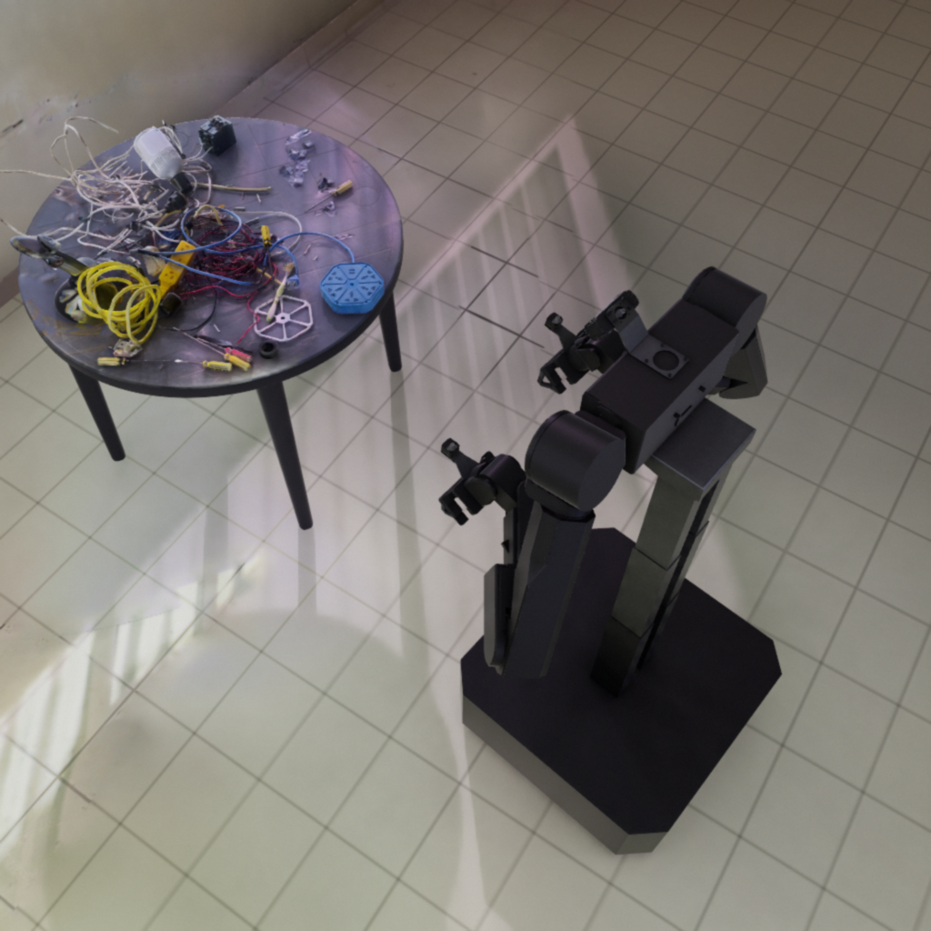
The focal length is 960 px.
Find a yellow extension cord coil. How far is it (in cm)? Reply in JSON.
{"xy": [127, 321], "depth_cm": 211.1}
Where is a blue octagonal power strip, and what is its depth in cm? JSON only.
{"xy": [343, 292], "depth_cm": 227.4}
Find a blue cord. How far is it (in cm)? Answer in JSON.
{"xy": [240, 223], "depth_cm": 238.1}
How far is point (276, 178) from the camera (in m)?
2.543
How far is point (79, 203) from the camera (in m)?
2.483
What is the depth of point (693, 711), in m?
2.245
